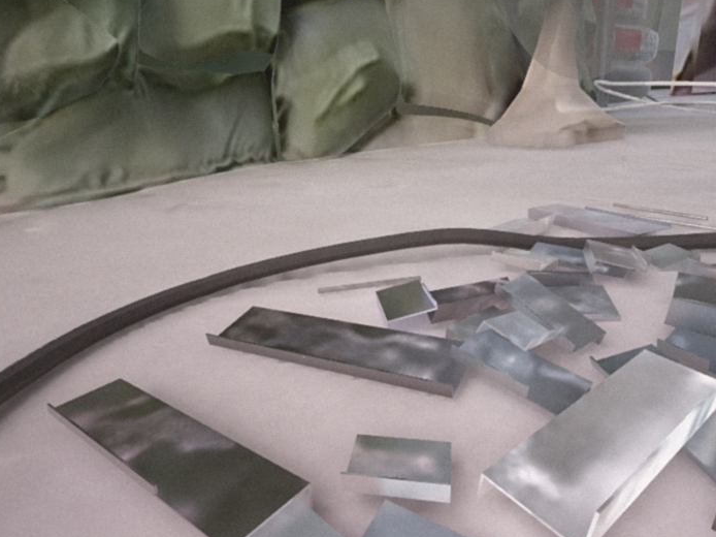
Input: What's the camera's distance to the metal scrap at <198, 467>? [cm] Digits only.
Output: 8.2
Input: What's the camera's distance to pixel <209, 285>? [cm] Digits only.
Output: 17.2
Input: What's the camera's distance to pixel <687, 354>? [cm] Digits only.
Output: 11.1
